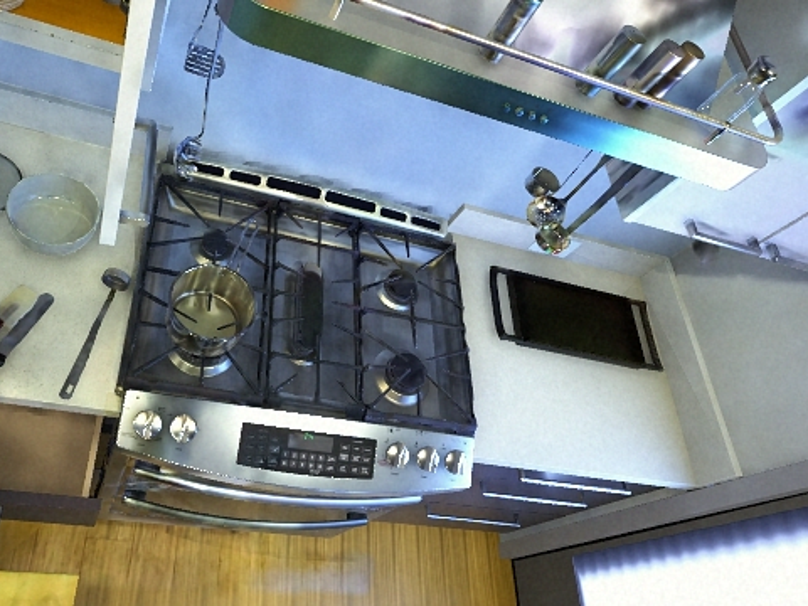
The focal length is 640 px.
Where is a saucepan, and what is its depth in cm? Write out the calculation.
Location: (223, 278)
Edges: (170, 286), (252, 288)
Span in pixels = √((252 - 170)² + (288 - 286)²) = 82 px
True span ≈ 16.1 cm
Depth = focal length × true span / span in pixels = 640 × 16.1 / 82 = 125.7 cm
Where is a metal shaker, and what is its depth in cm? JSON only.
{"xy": [630, 44], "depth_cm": 72.4}
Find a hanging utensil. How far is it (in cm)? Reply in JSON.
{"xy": [552, 209], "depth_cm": 131.2}
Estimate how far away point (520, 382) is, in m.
1.596
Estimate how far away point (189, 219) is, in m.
1.525
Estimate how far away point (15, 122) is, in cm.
143.2
